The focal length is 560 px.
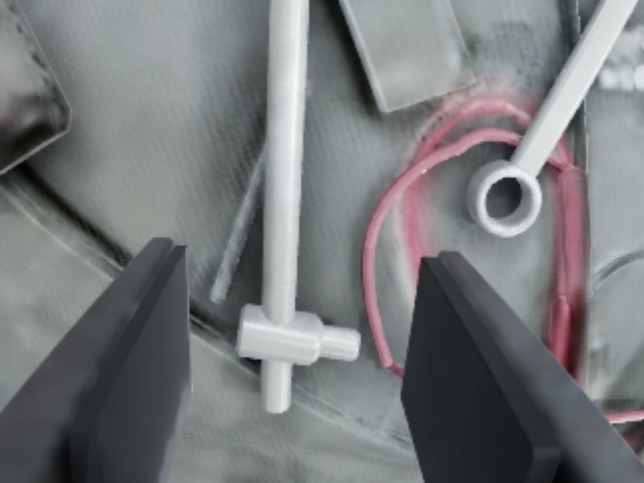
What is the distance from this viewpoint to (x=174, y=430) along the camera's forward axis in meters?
0.08

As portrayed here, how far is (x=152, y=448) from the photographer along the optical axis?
0.07 meters

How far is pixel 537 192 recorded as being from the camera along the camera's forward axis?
0.479 feet

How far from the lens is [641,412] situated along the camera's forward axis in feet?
0.57

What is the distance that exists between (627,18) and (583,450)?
13.7 centimetres

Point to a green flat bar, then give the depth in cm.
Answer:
[425,42], 13.3 cm

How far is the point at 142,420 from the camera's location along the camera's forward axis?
0.202 ft

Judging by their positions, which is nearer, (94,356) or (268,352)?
(94,356)

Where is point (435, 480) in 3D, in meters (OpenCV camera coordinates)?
(0.016, 0.033, 0.073)

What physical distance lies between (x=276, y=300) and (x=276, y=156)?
3.8cm

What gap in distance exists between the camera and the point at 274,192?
0.453 ft

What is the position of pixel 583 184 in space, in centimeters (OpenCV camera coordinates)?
(7.2, -1.7, 14.5)

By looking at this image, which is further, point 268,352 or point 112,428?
point 268,352

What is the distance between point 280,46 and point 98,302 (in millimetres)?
82

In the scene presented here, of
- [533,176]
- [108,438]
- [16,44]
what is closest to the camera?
[108,438]

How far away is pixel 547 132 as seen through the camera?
143 mm

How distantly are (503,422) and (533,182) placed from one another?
0.11 meters

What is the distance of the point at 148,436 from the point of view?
0.212 feet
